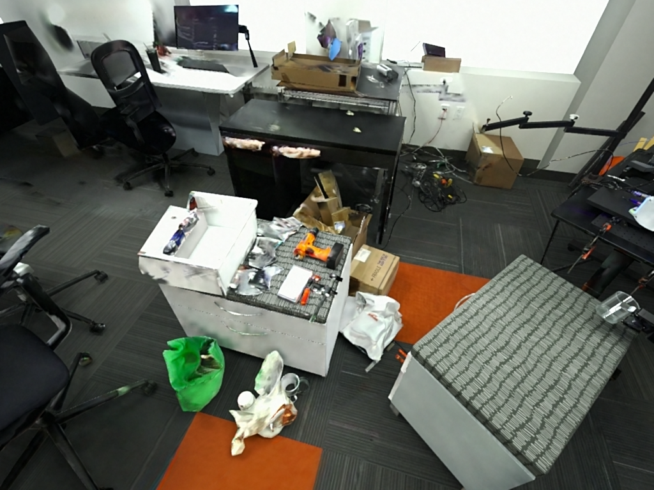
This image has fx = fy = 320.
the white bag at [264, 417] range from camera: 5ft
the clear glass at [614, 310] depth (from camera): 4ft
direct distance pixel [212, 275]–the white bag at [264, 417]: 2ft
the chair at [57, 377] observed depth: 4ft
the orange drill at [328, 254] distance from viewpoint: 4ft
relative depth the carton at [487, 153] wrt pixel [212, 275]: 5ft
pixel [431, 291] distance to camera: 7ft
